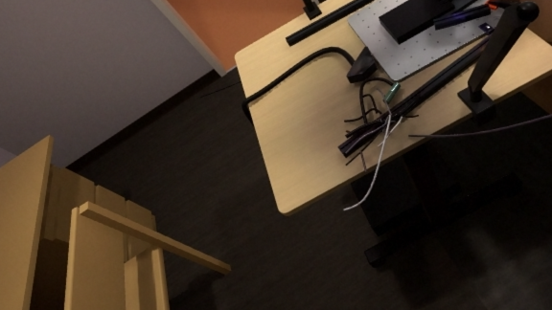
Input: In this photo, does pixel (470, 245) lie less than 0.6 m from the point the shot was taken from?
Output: no
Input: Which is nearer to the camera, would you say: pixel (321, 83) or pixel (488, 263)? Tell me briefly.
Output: Closer: pixel (321, 83)
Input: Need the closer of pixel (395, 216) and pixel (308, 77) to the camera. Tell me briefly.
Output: Pixel (308, 77), it seems.
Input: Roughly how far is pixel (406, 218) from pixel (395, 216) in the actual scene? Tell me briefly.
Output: ~0.07 m
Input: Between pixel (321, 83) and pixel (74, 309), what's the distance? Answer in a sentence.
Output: It comes to 0.90 m.
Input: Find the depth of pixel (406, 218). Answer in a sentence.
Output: I'd say 1.45 m.
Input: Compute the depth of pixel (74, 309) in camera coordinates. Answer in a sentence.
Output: The camera is 1.11 m from pixel (74, 309).
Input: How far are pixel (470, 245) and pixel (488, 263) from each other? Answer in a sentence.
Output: It's about 0.09 m.
